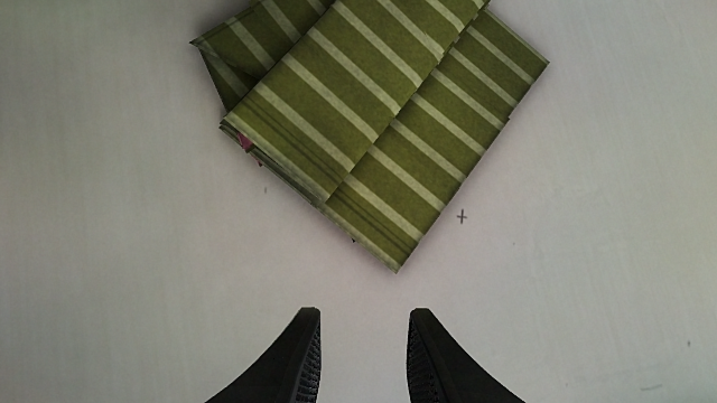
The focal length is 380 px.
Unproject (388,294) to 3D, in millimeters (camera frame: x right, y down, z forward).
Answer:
(20, 63, 257)

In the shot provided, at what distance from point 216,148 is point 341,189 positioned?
0.291 feet

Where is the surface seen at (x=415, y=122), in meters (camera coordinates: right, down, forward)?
(0.040, -0.055, 0.268)

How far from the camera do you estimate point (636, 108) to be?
31.8 centimetres

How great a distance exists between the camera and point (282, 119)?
23.5 centimetres

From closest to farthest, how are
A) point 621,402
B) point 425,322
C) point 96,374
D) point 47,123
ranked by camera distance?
point 425,322 < point 96,374 < point 47,123 < point 621,402

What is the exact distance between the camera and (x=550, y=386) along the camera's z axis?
263mm

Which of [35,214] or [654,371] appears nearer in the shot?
[35,214]

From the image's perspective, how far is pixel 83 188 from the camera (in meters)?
0.240

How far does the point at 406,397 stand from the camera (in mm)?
247

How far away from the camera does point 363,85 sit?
0.830 ft

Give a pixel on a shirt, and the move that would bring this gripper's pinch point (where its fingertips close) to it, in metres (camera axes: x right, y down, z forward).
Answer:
(385, 71), offset (0.017, -0.129, 0.137)

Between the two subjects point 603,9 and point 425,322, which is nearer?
point 425,322

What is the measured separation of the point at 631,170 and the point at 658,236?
5.5cm

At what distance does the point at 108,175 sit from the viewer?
0.244 metres

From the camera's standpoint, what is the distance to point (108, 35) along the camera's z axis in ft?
0.854

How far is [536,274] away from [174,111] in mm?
277

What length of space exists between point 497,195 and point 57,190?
0.293m
